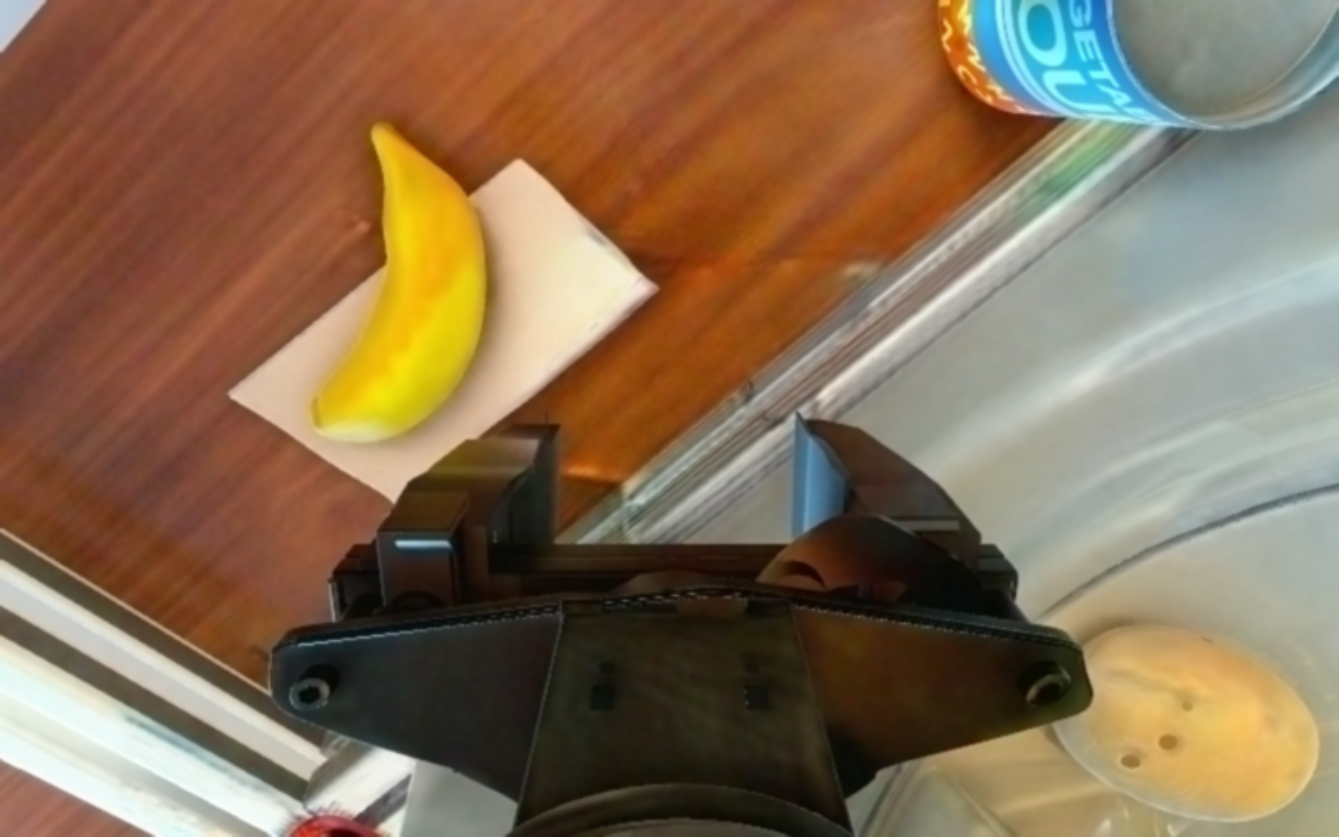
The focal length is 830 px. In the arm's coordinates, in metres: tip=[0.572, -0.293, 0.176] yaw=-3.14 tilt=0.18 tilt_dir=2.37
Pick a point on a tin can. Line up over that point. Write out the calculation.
Tin can: at (1012, 60)
Where the gripper would land: (629, 313)
Gap right in the picture ≈ 0.093 m
Gap up in the picture ≈ 0.074 m
Picture right, in the arm's axes = (cos(yaw), sin(yaw)) = (cos(-3.14), sin(-3.14)) = (-1.000, -0.002)
Picture up, in the arm's axes = (-sin(yaw), cos(yaw)) = (0.002, -1.000)
Move = gap right × picture right + gap up × picture up = 0.093 × (-1.000, -0.002) + 0.074 × (0.002, -1.000) = (-0.093, -0.074) m
New position = tip + move = (0.572, -0.293) + (-0.093, -0.074) = (0.479, -0.367) m
Distance to move = √((-0.093)² + (-0.074)²) = 0.119 m
Lined up to begin with (within 0.02 m)? 0.119 ≥ 0.02, so no
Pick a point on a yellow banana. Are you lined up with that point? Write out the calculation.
Yellow banana: at (424, 279)
Where the gripper would land: (629, 313)
Gap right in the picture ≈ -0.055 m
Gap up in the picture ≈ 0.021 m
Picture right, in the arm's axes = (cos(yaw), sin(yaw)) = (cos(-3.14), sin(-3.14)) = (-1.000, -0.002)
Picture up, in the arm's axes = (-sin(yaw), cos(yaw)) = (0.002, -1.000)
Move = gap right × picture right + gap up × picture up = -0.055 × (-1.000, -0.002) + 0.021 × (0.002, -1.000) = (0.055, -0.021) m
New position = tip + move = (0.572, -0.293) + (0.055, -0.021) = (0.627, -0.314) m
Distance to move = √(0.055² + (-0.021)²) = 0.059 m
Lined up (within 0.02 m)? 0.059 ≥ 0.02, so no
